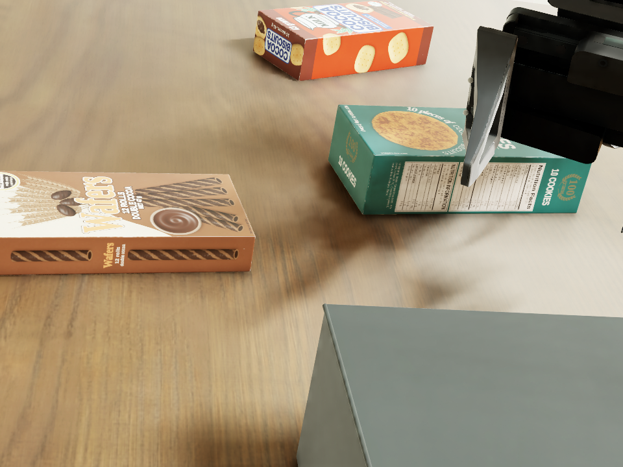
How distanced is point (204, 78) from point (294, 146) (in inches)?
4.87

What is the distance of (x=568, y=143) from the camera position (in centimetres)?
57.8

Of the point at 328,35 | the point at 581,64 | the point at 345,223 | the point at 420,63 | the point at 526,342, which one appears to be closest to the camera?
the point at 526,342

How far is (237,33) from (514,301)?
1.391ft

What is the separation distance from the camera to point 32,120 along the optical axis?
75.2 cm

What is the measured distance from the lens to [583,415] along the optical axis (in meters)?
0.416

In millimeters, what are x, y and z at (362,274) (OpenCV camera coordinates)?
(30, 24, 644)

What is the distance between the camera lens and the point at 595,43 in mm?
544

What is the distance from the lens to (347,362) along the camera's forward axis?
42.3 centimetres

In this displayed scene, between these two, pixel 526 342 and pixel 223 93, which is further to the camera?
pixel 223 93

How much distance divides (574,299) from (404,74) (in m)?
0.340

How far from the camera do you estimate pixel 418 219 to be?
714mm

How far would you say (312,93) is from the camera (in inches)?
34.30

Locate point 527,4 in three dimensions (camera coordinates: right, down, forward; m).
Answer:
(0.231, -0.244, 1.179)

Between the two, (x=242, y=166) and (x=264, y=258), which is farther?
(x=242, y=166)

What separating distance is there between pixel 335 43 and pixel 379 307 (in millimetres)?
467

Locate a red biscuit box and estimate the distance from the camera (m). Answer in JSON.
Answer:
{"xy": [328, 50], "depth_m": 0.889}

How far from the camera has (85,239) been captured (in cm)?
58.7
